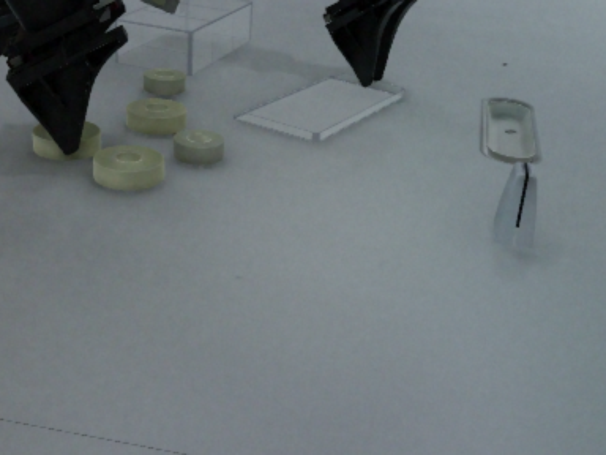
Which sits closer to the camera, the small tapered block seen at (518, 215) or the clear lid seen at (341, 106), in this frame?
the small tapered block
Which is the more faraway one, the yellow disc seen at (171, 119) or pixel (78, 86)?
the yellow disc seen at (171, 119)
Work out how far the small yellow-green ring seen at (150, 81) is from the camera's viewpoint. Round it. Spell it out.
ninety-four centimetres
